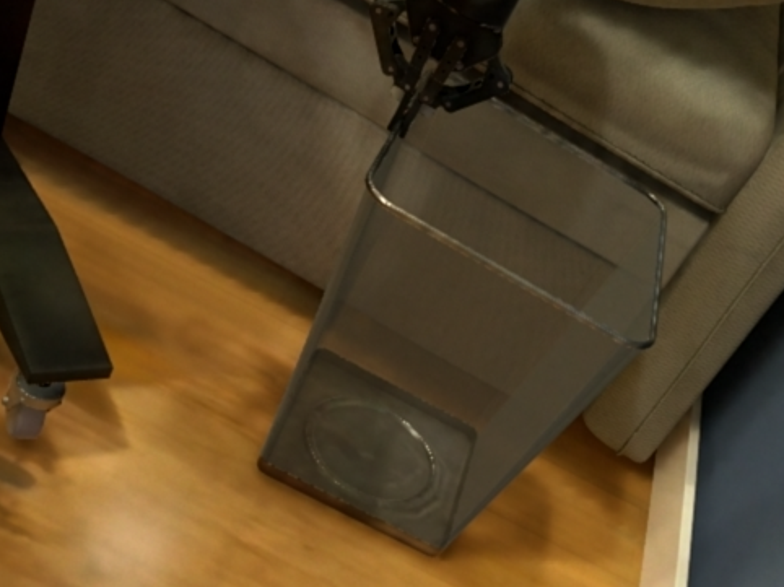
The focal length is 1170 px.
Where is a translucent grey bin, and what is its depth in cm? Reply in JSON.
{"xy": [540, 252], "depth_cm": 118.9}
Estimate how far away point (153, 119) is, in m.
1.27
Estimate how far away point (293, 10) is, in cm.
117.0
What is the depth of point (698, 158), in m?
1.17
